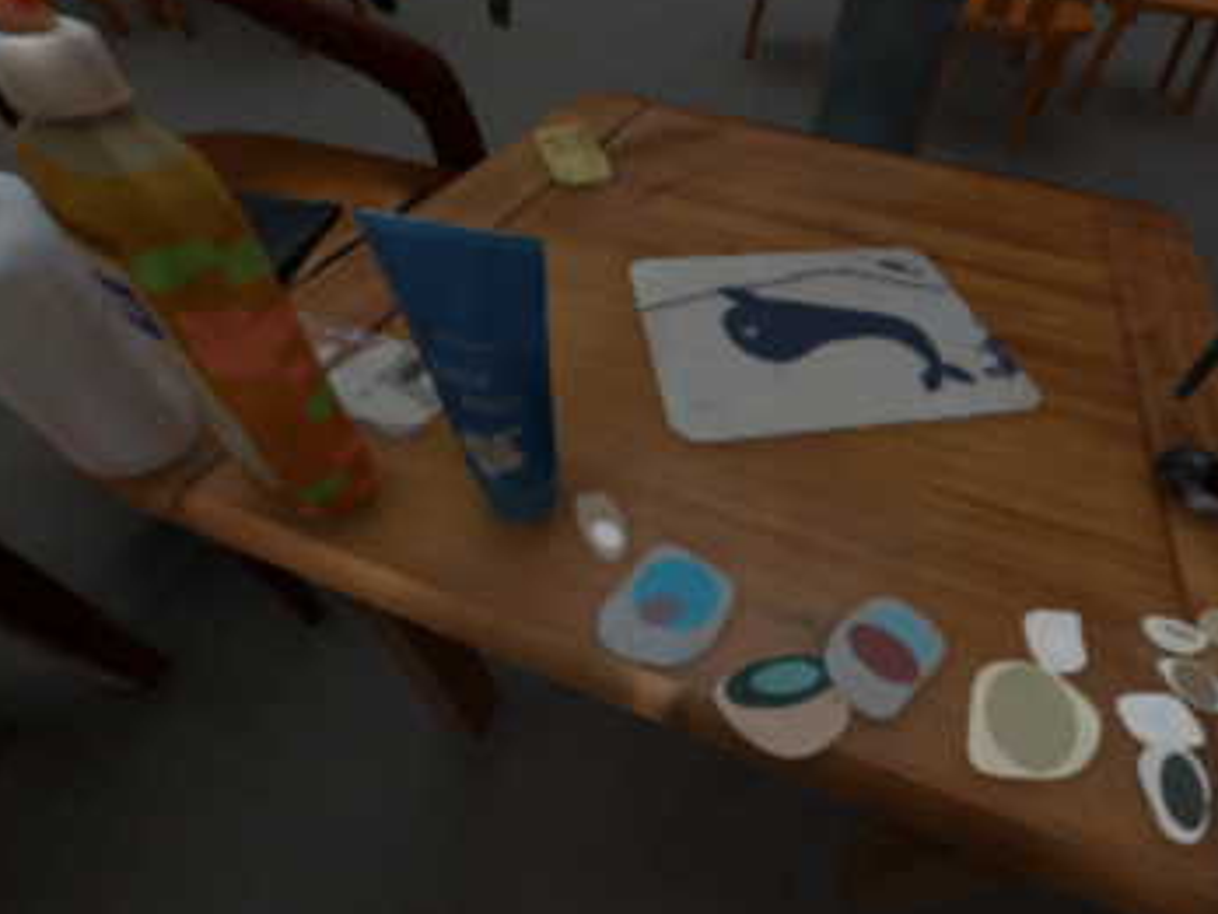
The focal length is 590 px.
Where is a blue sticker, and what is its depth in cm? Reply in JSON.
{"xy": [673, 583], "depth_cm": 30.0}
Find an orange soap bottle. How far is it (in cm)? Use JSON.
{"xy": [152, 218], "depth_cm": 18.9}
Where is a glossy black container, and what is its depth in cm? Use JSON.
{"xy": [1191, 467], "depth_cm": 35.3}
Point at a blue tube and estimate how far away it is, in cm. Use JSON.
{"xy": [495, 397], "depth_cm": 25.2}
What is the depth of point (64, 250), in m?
0.258
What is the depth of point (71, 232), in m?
0.205
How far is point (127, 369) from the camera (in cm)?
28.6
